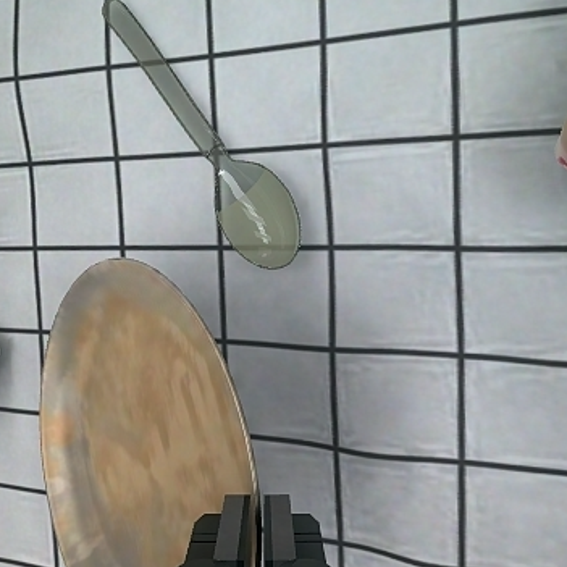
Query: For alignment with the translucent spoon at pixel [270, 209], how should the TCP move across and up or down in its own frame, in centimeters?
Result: 0.4 to the right; 8.1 up
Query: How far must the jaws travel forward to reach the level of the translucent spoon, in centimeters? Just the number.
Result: 10.4
